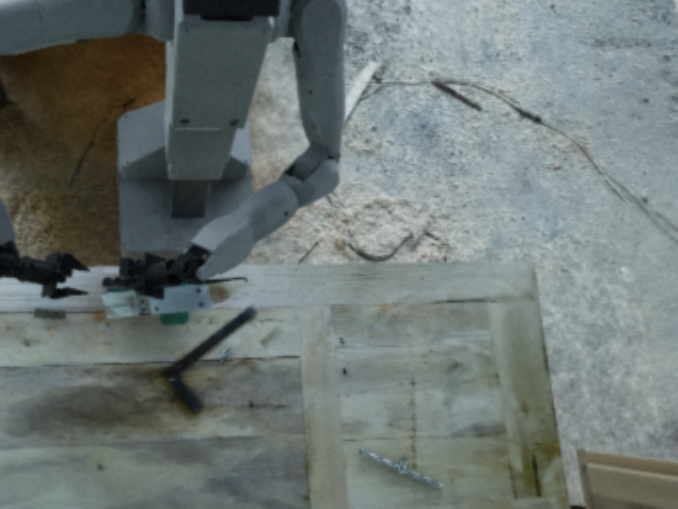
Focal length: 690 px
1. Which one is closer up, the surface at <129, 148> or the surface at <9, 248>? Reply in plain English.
Of the surface at <129, 148> and the surface at <9, 248>, the camera is closer to the surface at <9, 248>.
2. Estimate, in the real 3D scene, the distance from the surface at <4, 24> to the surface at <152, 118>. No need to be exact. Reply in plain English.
The direct distance between the surface at <4, 24> and the surface at <152, 118> works out to 1.1 m.
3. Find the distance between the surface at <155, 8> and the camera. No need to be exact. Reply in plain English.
Seen from the camera, the surface at <155, 8> lies at a depth of 1.4 m.
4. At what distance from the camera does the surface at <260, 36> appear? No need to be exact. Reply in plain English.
The camera sees the surface at <260, 36> at a depth of 1.3 m.
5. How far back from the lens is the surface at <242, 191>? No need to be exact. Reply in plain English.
The distance from the camera to the surface at <242, 191> is 2.6 m.
